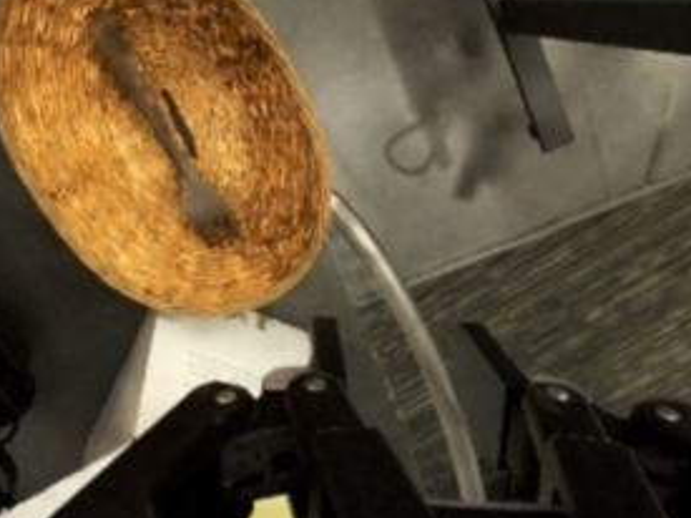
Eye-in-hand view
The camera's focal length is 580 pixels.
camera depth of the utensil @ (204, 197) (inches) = 14
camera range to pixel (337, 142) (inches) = 50
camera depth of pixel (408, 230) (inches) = 55
